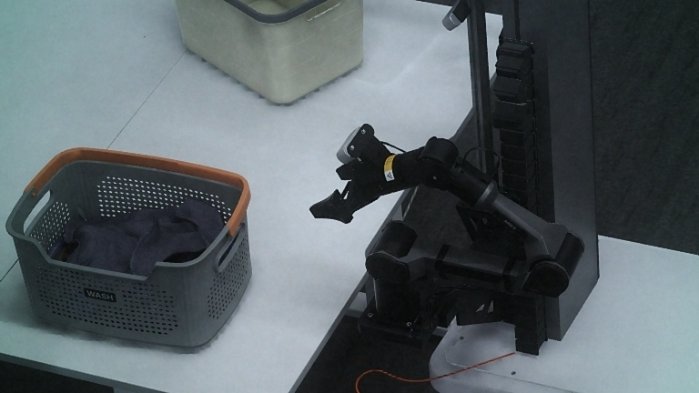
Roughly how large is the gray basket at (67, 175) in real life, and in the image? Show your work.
Real span ≈ 42.0 cm
Opposite edges: (5, 225), (251, 266)
Apparent span = sqrt((251 - 5)^2 + (266 - 225)^2) = 249 px
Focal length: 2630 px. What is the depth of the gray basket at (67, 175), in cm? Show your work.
Distance from the camera = focal length * real span / apparent span = 2630 * 42.0 / 249 = 443.6 cm
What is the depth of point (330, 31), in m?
4.888
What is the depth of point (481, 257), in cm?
423.1
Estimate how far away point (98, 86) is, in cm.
501.7
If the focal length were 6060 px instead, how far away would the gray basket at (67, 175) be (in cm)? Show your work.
Distance from the camera = focal length * real span / apparent span = 6060 * 42.0 / 249 = 1022.2 cm
